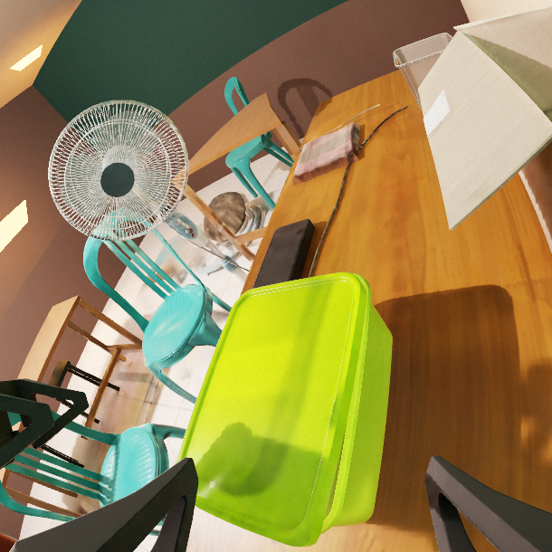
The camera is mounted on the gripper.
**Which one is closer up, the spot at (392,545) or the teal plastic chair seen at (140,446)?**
the spot at (392,545)

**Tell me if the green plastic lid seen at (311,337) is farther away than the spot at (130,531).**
yes

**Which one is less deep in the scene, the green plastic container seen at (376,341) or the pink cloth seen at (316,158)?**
the green plastic container

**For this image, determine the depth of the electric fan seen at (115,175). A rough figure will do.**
83 centimeters

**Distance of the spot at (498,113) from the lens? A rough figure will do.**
22 centimeters

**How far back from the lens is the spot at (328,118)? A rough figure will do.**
88 centimeters

